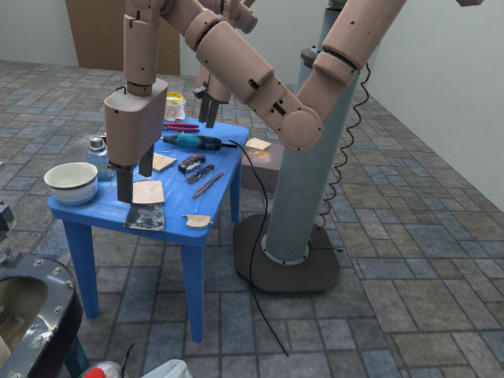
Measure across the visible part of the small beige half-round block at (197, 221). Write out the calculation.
Physical size ≈ 6.0 cm
Edges: (187, 221), (211, 221)
Size in the image = 211 − 187 = 24 px
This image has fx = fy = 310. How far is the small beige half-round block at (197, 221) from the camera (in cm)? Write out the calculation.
Depth = focal length × physical size ÷ size in the image = 310 × 6.0 ÷ 24 = 77.5 cm
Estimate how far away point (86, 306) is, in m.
1.00
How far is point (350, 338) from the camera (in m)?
1.09
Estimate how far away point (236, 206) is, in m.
1.44
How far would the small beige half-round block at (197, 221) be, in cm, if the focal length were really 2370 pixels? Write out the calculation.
Depth = focal length × physical size ÷ size in the image = 2370 × 6.0 ÷ 24 = 592.5 cm
